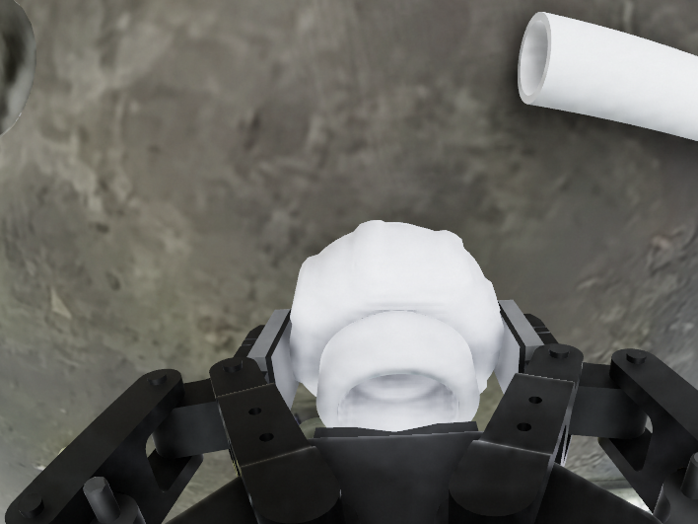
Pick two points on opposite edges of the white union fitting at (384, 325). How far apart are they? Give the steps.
Physical size ≈ 5.9 cm
Edge pixels: (291, 319), (503, 333)
Size in pixels = sqrt((503 - 291)^2 + (333 - 319)^2) = 212 px
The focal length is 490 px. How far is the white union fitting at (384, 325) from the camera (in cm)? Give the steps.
Distance = focal length * physical size / size in pixels = 490 * 5.9 / 212 = 13.6 cm
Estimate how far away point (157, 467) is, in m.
0.10
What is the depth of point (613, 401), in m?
0.10
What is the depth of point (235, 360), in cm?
11.1
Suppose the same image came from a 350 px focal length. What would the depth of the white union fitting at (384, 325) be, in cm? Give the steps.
Distance = focal length * physical size / size in pixels = 350 * 5.9 / 212 = 9.7 cm
